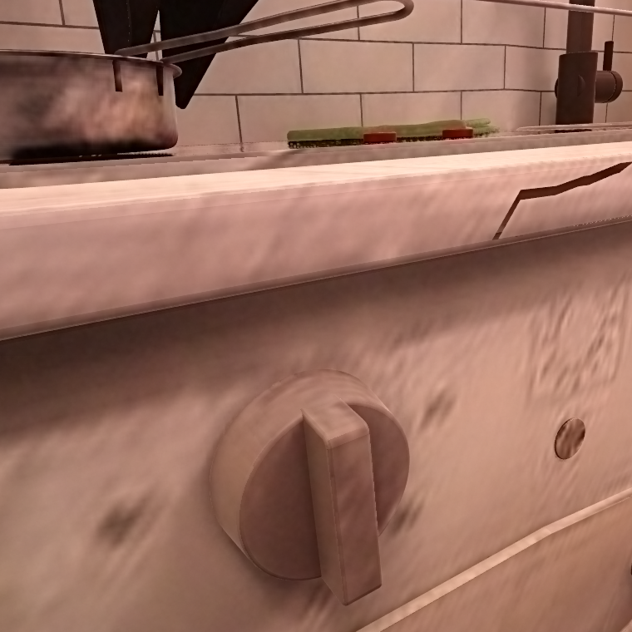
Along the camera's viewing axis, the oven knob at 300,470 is 105 millimeters out.
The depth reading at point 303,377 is 112 millimeters.
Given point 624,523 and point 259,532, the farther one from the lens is point 624,523.
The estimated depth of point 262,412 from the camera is 106 millimeters.
